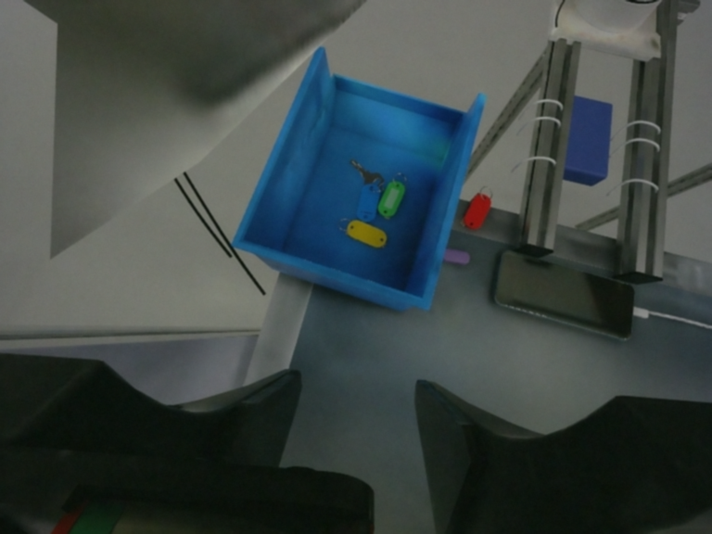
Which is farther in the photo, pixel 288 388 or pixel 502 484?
pixel 288 388

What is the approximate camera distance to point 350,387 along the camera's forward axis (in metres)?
0.324

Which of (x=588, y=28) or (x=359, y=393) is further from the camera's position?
(x=588, y=28)

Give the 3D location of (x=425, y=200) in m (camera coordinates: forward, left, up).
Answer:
(0.368, -0.085, 0.081)

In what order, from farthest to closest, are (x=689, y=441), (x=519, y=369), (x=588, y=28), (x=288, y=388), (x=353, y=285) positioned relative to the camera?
(x=588, y=28) > (x=519, y=369) > (x=353, y=285) > (x=288, y=388) > (x=689, y=441)

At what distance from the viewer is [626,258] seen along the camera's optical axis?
1.153 ft

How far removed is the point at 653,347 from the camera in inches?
13.41

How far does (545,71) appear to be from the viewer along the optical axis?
0.402m

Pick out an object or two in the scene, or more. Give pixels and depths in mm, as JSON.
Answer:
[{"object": "red key tag", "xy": [482, 208], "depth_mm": 365}, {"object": "phone", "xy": [539, 280], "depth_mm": 344}, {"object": "blue parts bin", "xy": [306, 184], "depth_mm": 364}]

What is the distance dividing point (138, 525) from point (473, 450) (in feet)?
0.254

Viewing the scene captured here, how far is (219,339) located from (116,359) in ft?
0.397

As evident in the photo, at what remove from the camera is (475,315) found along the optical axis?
34.3cm

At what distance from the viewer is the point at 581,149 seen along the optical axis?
372 mm

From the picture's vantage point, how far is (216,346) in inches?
10.71

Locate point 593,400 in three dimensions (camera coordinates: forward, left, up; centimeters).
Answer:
(32.7, -25.9, -14.5)

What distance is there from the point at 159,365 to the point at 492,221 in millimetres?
362

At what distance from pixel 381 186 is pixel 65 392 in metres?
0.357

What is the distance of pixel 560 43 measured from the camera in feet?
1.267
